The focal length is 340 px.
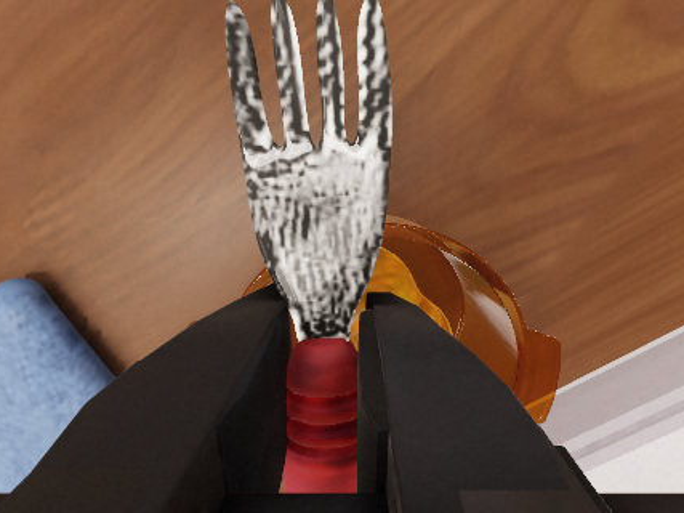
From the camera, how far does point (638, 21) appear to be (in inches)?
4.16

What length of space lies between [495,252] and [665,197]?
63mm

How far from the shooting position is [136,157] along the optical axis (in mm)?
121

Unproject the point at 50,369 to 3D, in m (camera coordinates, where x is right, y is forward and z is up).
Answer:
(-0.108, 0.127, -0.042)

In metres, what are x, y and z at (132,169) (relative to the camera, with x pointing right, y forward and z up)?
(-0.075, 0.122, 0.031)

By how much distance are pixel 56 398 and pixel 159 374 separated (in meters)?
0.13

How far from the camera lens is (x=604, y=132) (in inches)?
4.50

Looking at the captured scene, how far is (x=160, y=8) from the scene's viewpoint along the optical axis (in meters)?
0.11

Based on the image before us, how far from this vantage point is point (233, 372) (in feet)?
0.13

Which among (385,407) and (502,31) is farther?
(502,31)

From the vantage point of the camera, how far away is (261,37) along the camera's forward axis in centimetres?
11.0

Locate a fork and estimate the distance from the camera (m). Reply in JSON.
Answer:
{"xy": [301, 196], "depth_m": 0.058}

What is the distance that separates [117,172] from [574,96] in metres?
0.16

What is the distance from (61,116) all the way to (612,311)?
216mm

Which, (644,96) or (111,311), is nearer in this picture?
(644,96)

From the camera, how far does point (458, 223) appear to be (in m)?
0.12

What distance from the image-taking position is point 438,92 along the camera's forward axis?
0.370ft

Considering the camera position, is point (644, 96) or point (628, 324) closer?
point (644, 96)
